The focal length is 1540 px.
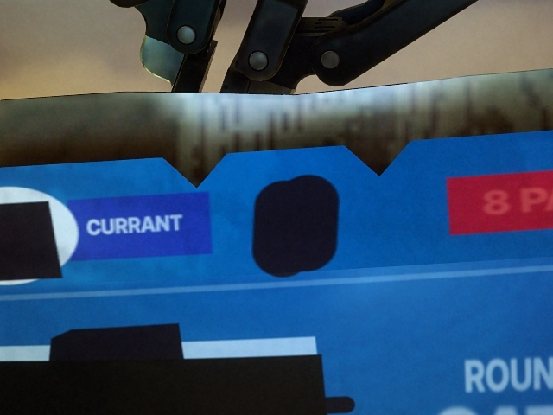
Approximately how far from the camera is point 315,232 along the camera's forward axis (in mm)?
321

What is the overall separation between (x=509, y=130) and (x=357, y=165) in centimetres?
4.2

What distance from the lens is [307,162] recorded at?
32.1cm

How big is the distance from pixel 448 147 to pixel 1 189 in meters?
0.096

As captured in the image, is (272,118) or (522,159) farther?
(272,118)

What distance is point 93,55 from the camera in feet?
6.257

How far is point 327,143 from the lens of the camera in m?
0.349

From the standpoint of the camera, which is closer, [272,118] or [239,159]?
[239,159]

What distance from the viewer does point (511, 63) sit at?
74.73 inches

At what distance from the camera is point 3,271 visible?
33.2 cm

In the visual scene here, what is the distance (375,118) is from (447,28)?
1558 millimetres

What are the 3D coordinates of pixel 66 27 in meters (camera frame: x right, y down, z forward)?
(-0.260, -0.222, 1.895)

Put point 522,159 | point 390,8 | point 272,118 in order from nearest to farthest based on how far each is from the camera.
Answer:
point 522,159, point 272,118, point 390,8

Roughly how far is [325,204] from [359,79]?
1.599 metres

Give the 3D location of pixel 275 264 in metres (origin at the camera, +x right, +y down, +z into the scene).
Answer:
(0.000, 0.012, 0.322)

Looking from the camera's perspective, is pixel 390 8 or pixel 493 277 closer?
pixel 493 277

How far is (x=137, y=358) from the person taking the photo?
334 millimetres

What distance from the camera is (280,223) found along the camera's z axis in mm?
322

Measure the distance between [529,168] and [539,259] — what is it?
0.062 ft

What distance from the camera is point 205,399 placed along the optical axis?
1.101 feet

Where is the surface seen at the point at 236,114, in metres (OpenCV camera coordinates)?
(-0.009, -0.021, 0.348)

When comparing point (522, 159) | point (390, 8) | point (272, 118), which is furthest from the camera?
point (390, 8)
